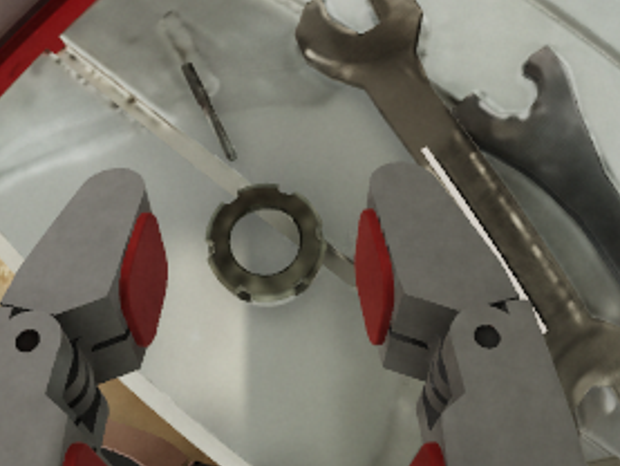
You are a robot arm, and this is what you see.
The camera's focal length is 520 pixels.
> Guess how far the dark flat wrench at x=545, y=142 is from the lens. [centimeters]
About 21.7 cm.
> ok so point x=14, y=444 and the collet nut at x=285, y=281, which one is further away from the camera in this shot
The collet nut at x=285, y=281 sits farther back.
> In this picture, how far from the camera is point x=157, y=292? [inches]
It's 5.6 in away.
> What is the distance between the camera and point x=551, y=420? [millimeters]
Point x=551, y=420 sits about 90 mm away.
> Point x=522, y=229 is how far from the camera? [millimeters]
It's roughly 201 mm from the lens.
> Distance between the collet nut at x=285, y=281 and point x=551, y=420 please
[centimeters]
It comes to 11.0 cm.
